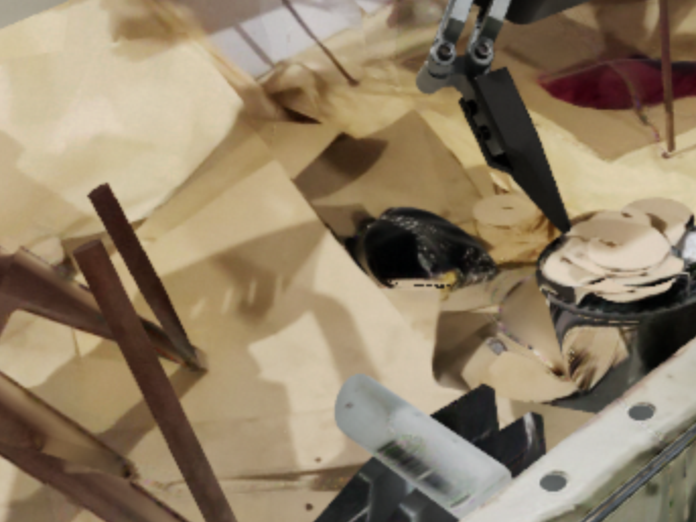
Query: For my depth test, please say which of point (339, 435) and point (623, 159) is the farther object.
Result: point (623, 159)
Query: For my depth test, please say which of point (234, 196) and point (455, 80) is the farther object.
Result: point (234, 196)
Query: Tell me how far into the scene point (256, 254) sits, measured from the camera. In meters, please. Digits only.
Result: 2.06
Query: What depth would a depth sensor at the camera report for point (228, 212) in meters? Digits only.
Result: 2.22
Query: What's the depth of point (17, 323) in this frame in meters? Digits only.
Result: 2.00
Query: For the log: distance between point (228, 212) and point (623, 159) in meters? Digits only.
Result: 0.74
